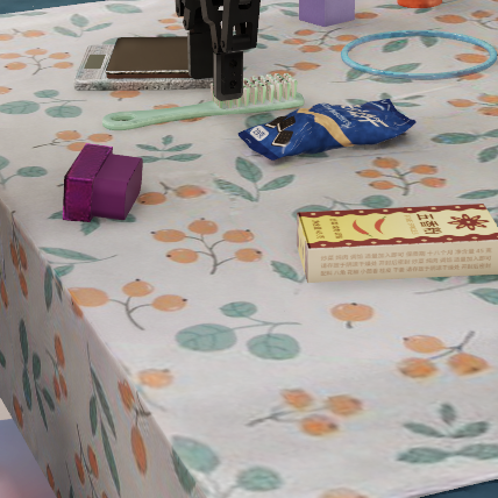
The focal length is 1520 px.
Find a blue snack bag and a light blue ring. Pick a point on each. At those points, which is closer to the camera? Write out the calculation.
Blue snack bag: pixel (291, 132), depth ≈ 109.9 cm
Light blue ring: pixel (456, 35), depth ≈ 134.3 cm
Comparison: 109.9 < 134.3
Closer: blue snack bag
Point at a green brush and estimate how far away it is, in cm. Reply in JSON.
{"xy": [274, 95], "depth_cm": 120.8}
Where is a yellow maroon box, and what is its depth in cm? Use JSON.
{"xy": [341, 256], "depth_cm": 90.6}
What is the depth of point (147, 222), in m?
1.004
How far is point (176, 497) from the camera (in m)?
0.762
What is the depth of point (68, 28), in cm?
144.1
